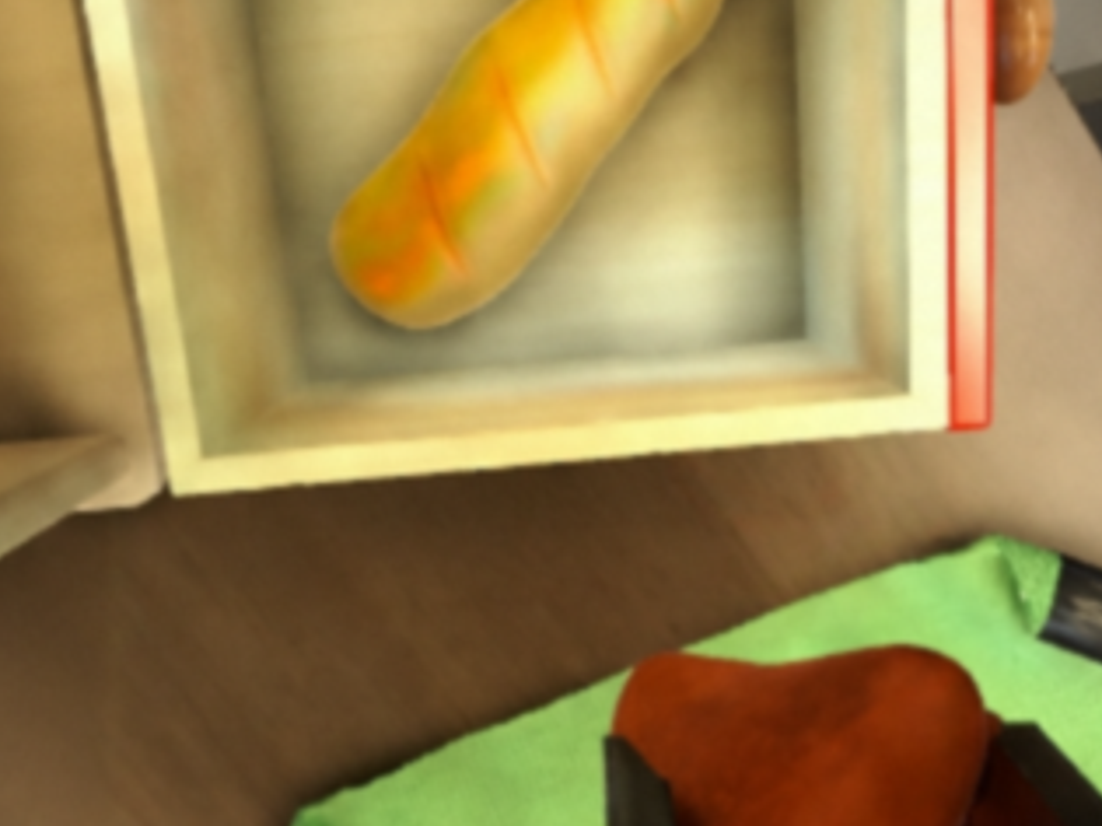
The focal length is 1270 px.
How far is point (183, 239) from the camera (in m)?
0.19
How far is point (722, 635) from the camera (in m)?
0.29
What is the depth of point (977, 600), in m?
0.28
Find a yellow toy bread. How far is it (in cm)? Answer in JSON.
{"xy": [456, 253], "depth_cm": 23.7}
